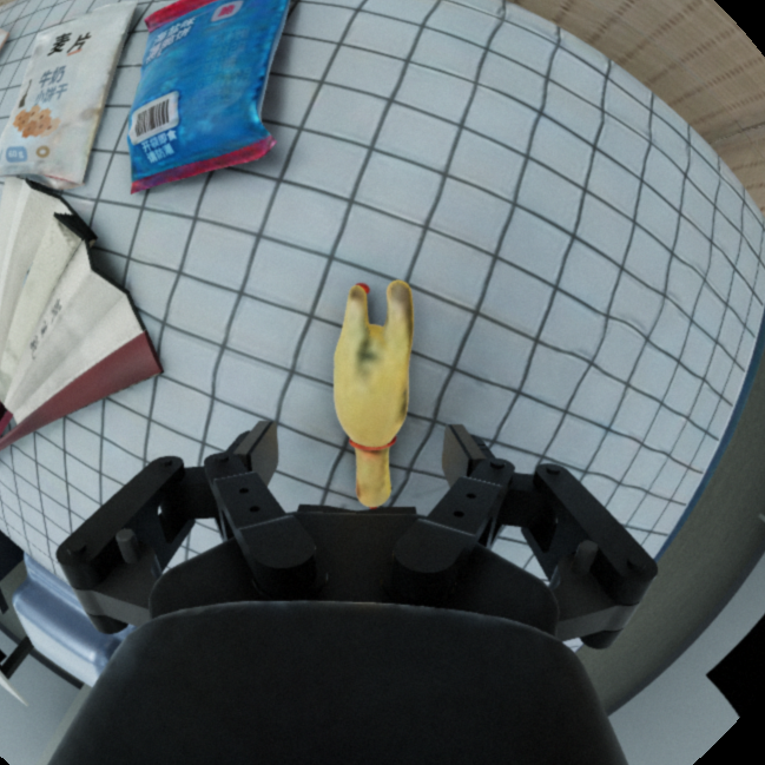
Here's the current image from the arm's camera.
The straight-line distance between the gripper tips and the yellow rubber chicken at pixel (360, 414) is 33 mm.
The gap between the jaw tips and the blue snack bag at pixel (242, 25) is about 253 mm.
Straight-line range from the fingertips to the white snack bag at pixel (54, 159): 303 mm.
For the TCP to aim directly at the folding paper fan at pixel (27, 335), the required in-plane correction is 266 mm left and 48 mm up.
Relative to the fingertips, the closer of the spot at (101, 287) and the spot at (507, 364) is the spot at (507, 364).
